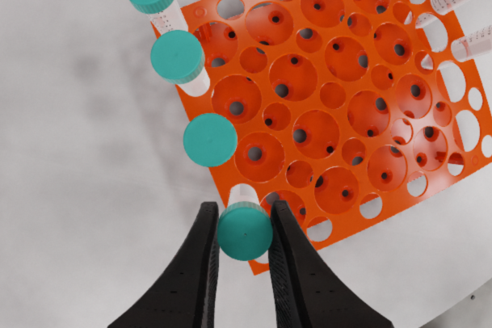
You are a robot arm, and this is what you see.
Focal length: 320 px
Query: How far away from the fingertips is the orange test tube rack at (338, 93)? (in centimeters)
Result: 14.5
